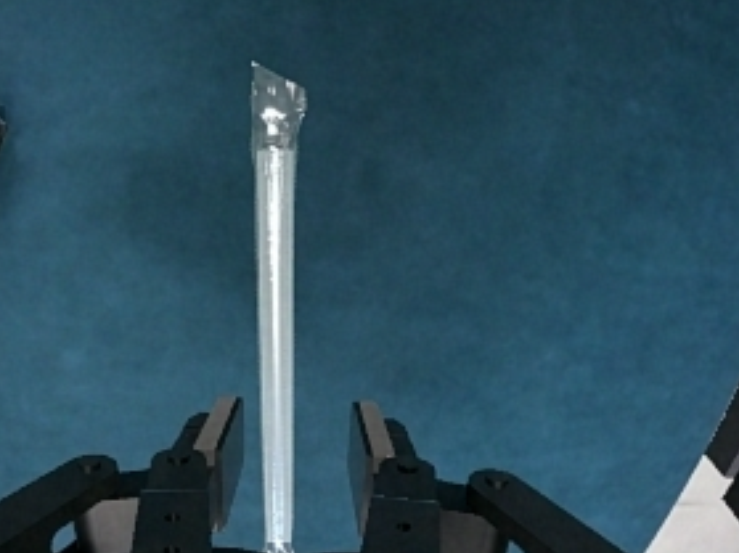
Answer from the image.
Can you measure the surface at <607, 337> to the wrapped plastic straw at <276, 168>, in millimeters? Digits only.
155
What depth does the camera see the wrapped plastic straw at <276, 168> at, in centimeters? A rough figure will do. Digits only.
18
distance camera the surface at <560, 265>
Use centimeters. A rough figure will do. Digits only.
22
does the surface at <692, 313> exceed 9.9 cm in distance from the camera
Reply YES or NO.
YES
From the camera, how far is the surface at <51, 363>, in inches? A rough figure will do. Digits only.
8
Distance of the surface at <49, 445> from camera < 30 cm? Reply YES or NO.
YES
